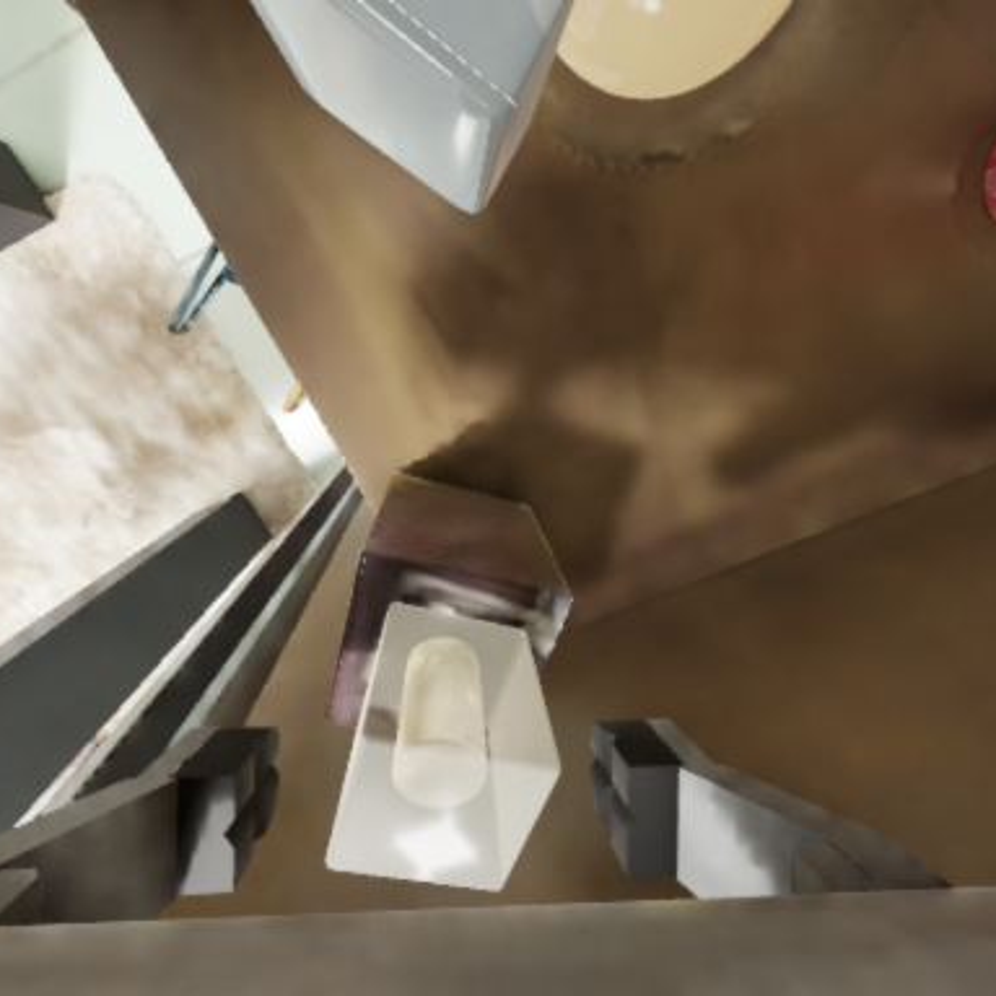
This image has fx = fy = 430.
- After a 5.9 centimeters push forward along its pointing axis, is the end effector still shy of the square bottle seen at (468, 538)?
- no
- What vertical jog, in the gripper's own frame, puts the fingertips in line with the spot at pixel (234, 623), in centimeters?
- The up/down offset of the spot at pixel (234, 623) from the tool axis, in the gripper's frame, is 4.8 centimeters down.
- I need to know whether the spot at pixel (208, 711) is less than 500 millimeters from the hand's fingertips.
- yes
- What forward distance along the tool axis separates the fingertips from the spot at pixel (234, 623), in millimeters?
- The spot at pixel (234, 623) is 261 millimeters ahead.
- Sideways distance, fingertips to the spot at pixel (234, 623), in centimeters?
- Looks like 16.5 centimeters to the left.
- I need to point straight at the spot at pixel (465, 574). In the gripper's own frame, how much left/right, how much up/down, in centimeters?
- The alignment correction needed for the spot at pixel (465, 574) in the gripper frame is 0.6 centimeters to the right and 3.3 centimeters up.
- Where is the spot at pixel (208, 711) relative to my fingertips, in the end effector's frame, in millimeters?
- It's 134 millimeters to the left, 72 millimeters down and 167 millimeters forward in the gripper's frame.
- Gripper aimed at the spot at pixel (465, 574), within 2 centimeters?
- no
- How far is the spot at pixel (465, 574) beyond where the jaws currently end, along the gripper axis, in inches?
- About 0.5 inches along the axis.
